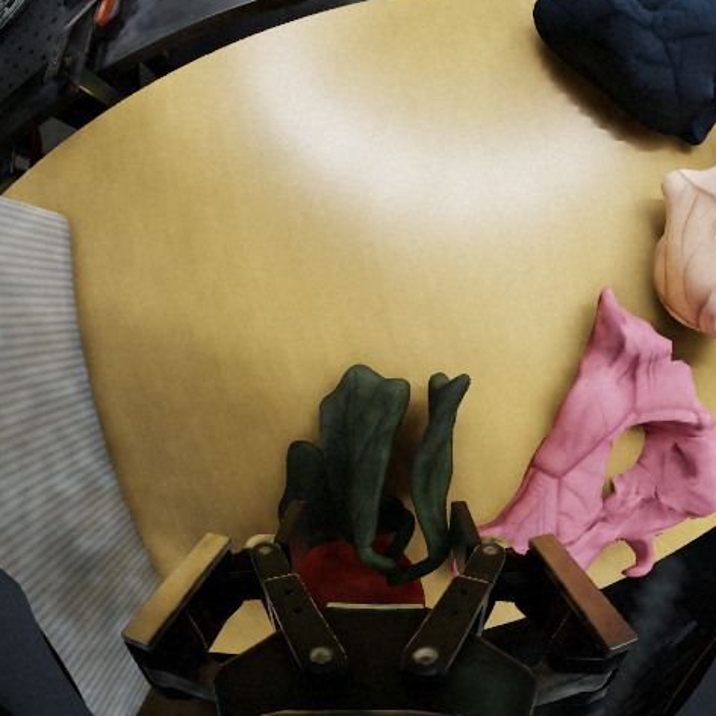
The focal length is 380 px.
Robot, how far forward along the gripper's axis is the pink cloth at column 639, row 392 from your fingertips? About 0.7 cm.
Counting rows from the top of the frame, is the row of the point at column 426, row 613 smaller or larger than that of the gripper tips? Larger.
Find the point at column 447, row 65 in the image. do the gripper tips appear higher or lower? Lower.
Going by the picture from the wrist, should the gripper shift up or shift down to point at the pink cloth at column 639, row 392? Up.
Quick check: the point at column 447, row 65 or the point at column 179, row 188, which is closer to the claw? The point at column 179, row 188.
